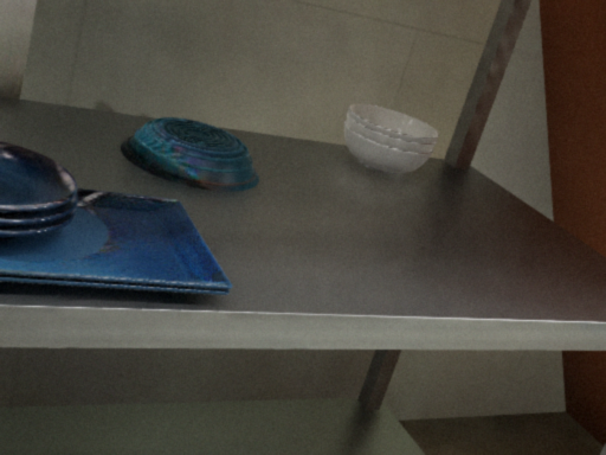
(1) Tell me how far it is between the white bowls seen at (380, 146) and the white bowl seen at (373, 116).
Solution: Straight line: 0.4 feet.
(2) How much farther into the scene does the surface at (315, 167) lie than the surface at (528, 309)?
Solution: 0.9 feet.
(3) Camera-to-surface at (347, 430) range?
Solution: Somewhere near 5.4 feet.
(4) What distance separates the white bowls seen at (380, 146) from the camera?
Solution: It's roughly 4.4 feet from the lens.
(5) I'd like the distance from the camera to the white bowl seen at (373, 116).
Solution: The depth is 4.8 feet.
